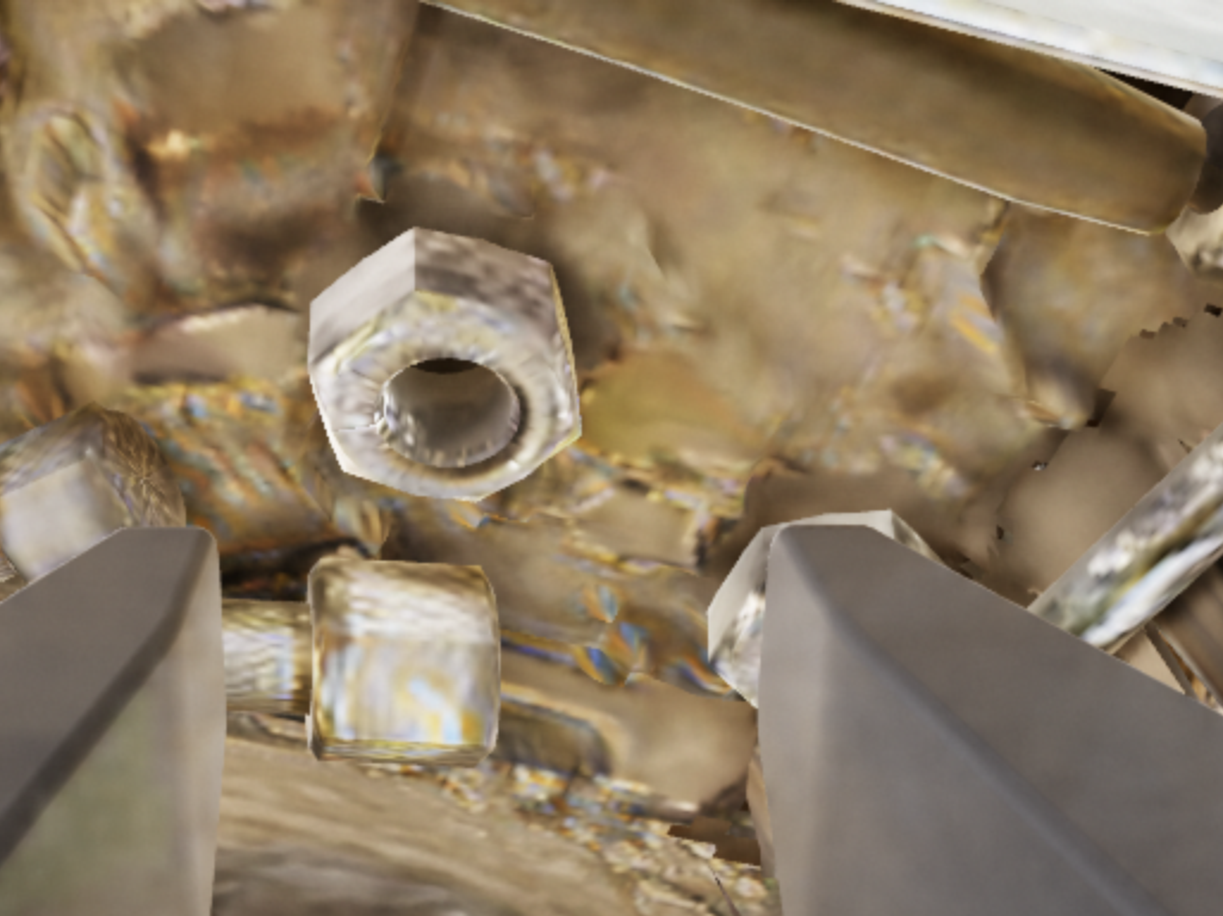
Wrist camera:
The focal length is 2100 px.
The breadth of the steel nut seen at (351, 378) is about 0.6 inches.
